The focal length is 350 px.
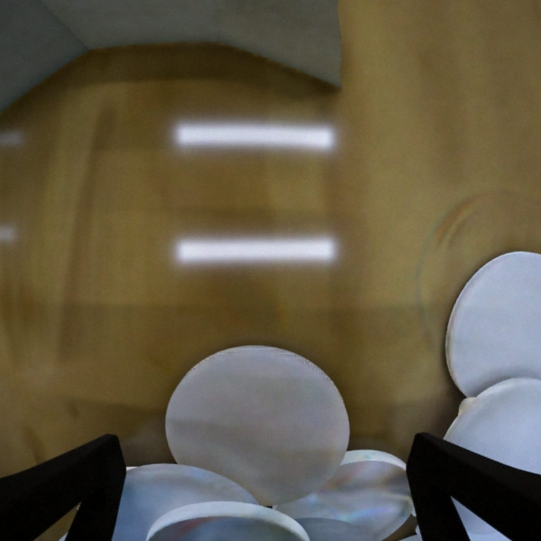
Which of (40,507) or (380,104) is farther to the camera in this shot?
(380,104)

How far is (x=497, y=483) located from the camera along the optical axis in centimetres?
4.5

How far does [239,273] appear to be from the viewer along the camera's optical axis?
0.097 metres

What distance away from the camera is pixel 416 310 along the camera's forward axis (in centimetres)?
10.2

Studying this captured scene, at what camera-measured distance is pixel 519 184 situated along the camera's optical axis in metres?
0.098

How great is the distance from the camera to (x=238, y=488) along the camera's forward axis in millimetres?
92

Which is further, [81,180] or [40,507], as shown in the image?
[81,180]

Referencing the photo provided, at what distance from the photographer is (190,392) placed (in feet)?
0.309

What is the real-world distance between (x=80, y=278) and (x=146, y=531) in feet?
0.279

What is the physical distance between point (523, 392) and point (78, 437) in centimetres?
14.8

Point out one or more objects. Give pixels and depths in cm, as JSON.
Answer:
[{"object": "white lid", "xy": [293, 413], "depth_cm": 9.3}]

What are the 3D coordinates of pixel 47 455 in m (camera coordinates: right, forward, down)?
(-0.084, 0.104, 0.072)

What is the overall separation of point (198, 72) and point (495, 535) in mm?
190

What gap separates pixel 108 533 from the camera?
63 mm

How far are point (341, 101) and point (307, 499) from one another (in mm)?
132

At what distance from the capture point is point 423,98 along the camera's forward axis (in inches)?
3.62

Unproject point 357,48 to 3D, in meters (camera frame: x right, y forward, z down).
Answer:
(0.026, 0.089, -0.066)
